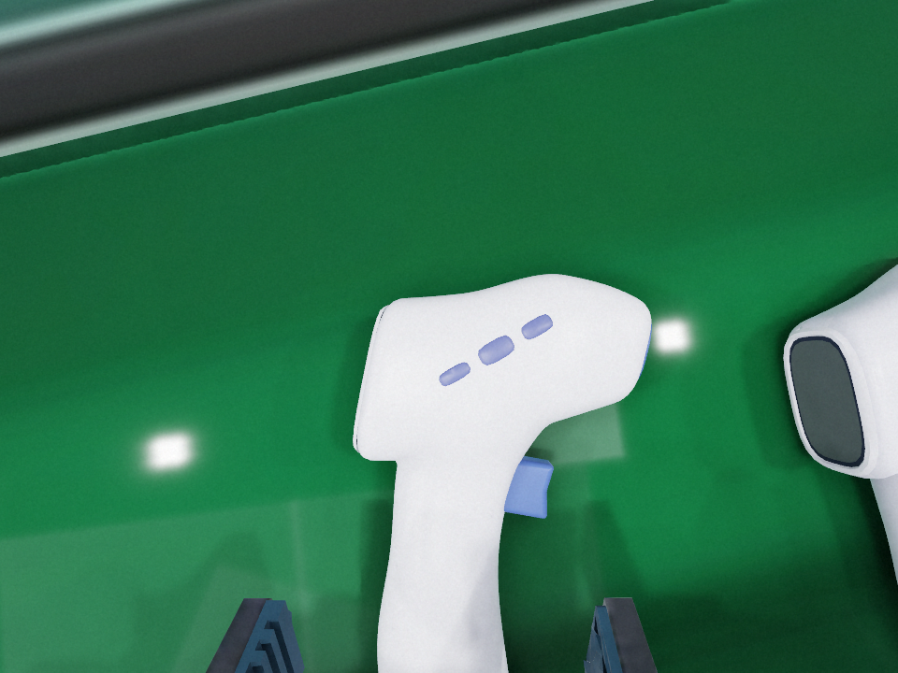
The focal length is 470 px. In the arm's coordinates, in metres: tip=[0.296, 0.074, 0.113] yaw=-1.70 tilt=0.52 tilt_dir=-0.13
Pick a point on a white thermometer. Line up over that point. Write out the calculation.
White thermometer: pixel (462, 382)
Spot straight below the gripper: (450, 570)
Error right in the picture ≈ 0.003 m
Error up in the picture ≈ 0.055 m
Picture right, in the arm's axes = (cos(yaw), sin(yaw)) = (cos(-1.70), sin(-1.70)) = (-0.129, -0.992)
Picture up, in the arm's axes = (-sin(yaw), cos(yaw)) = (0.992, -0.129)
Move = error right × picture right + error up × picture up = 0.003 × (-0.129, -0.992) + 0.055 × (0.992, -0.129) = (0.054, -0.010) m
Goal = tip + move = (0.296, 0.074) + (0.054, -0.010) = (0.350, 0.064) m
Distance to move = √(0.054² + (-0.010)²) = 0.055 m
Lined up already (within 0.02 m)? 0.055 ≥ 0.02, so no
